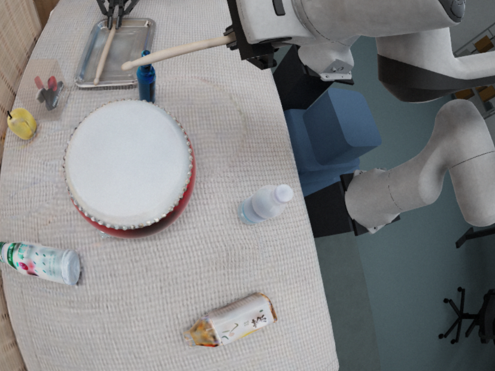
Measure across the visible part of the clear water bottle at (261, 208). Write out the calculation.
Real size ~ 5.0 cm
Opposite edges: (253, 193), (267, 219)
Size in pixels = sqrt((267 - 253)**2 + (219 - 193)**2) = 30 px
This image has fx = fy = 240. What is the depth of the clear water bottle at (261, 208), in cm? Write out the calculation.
Distance from the camera = focal length * real size / size in pixels = 240 * 5.0 / 30 = 40.0 cm
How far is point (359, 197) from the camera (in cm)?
58.2
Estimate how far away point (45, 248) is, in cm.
27.4
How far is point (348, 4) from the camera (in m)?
0.154
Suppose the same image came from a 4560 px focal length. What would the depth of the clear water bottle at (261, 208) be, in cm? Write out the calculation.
Distance from the camera = focal length * real size / size in pixels = 4560 * 5.0 / 30 = 760.0 cm
